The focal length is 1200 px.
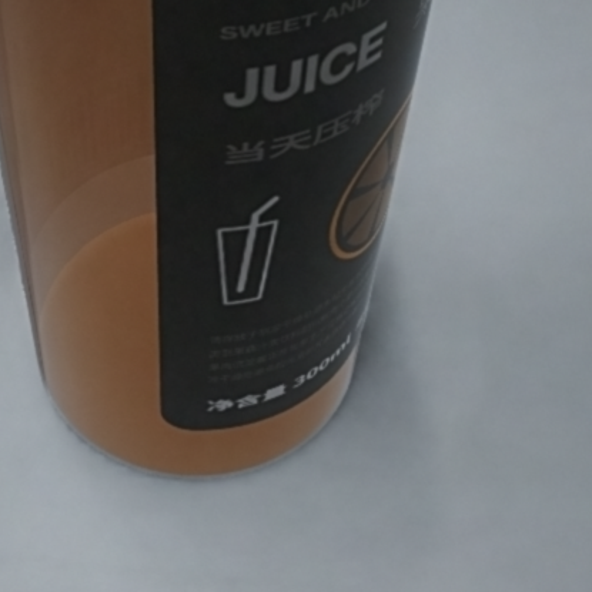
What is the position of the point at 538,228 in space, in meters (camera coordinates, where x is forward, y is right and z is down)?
(0.218, 0.043, -0.012)

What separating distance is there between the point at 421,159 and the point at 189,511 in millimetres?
83

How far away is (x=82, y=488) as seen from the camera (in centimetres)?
18.3

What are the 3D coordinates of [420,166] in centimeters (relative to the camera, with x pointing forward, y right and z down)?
(22.5, 2.3, -2.4)

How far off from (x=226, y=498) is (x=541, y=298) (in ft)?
0.216

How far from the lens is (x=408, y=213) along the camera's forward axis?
0.218 m

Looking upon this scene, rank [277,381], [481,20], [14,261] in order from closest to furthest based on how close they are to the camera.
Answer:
[277,381] → [14,261] → [481,20]

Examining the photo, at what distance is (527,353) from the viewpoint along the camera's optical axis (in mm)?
203

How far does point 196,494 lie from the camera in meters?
0.184

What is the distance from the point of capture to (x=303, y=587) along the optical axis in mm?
177

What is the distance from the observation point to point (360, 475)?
0.188 meters

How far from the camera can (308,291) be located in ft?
0.493

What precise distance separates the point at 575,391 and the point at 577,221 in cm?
3.6

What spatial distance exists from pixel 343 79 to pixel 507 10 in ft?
0.464

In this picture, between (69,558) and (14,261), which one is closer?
(69,558)

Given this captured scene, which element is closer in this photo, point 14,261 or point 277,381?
point 277,381

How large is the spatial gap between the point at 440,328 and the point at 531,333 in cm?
1.5

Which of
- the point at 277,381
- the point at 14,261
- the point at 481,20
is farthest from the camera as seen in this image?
the point at 481,20

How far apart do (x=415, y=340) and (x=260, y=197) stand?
79mm

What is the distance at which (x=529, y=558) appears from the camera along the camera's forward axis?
0.182 meters

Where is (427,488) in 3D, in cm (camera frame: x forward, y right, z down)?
(18.8, 2.0, 2.9)

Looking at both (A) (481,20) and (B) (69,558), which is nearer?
(B) (69,558)

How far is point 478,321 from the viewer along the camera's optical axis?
206 millimetres
